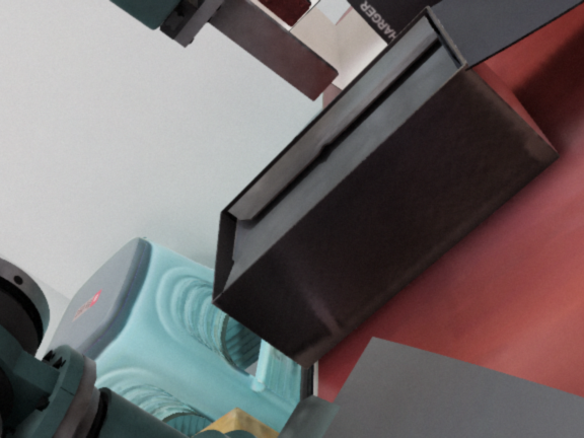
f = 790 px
Could you estimate how far pixel <270, 223> is from the camera?
Answer:
0.436 meters
Could you estimate how far the black cardboard box seen at <407, 188> is from the camera?
Answer:
0.392 meters
Could you estimate how far pixel <406, 196> is from the camera?
Answer:
0.395 meters
Could you estimate how far pixel <485, 179> is from the camera?
Answer:
0.391 meters
Could you estimate how far pixel <542, 215> is from the camera?
Answer:
0.370 meters
Could you estimate how far pixel <193, 276> is from the camera?
Answer:
1.642 meters
